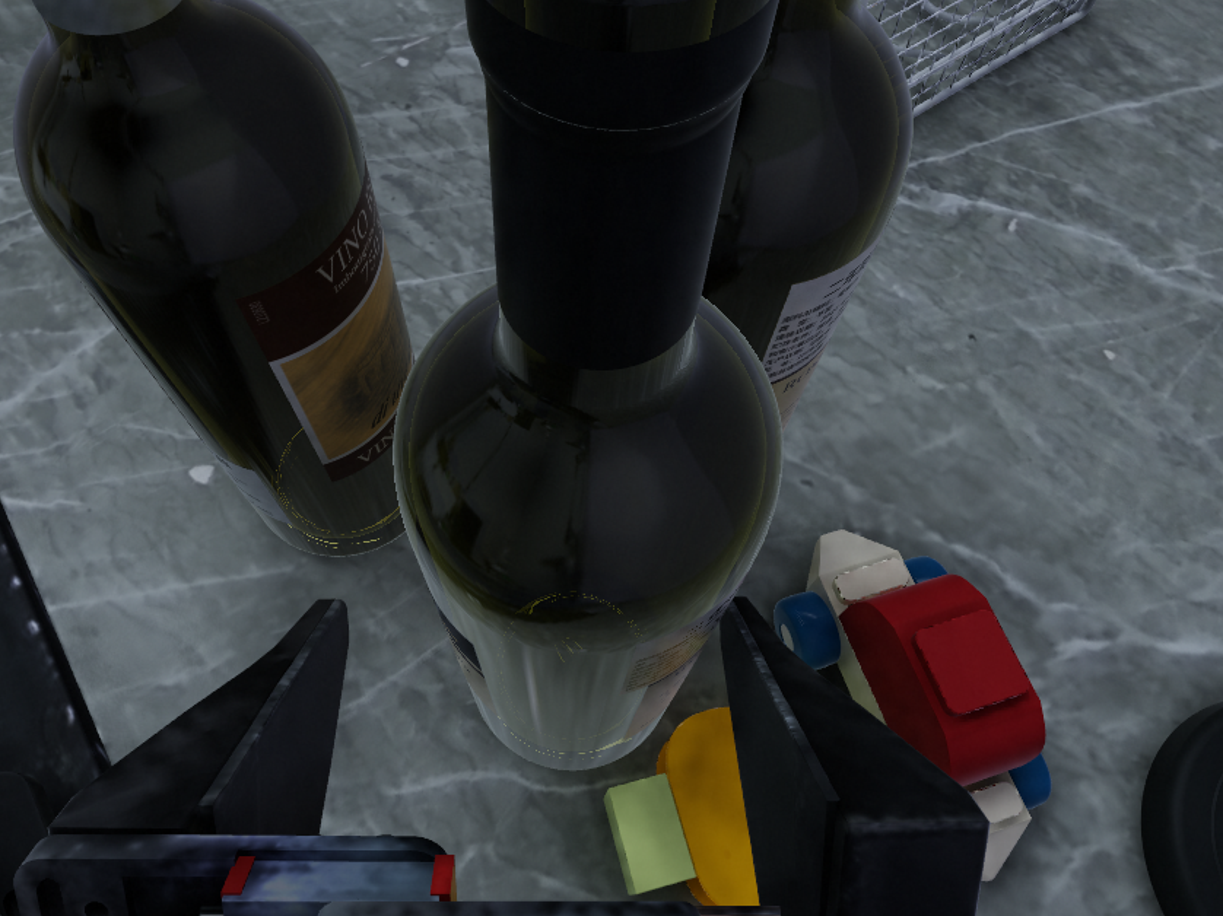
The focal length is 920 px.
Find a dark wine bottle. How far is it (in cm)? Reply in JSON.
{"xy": [634, 536], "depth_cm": 14.5}
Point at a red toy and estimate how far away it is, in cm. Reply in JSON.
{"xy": [915, 683], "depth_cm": 27.8}
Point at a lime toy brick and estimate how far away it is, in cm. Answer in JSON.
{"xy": [657, 856], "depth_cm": 28.6}
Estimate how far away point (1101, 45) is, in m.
0.489
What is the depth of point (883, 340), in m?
0.408
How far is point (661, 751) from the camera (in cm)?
32.9
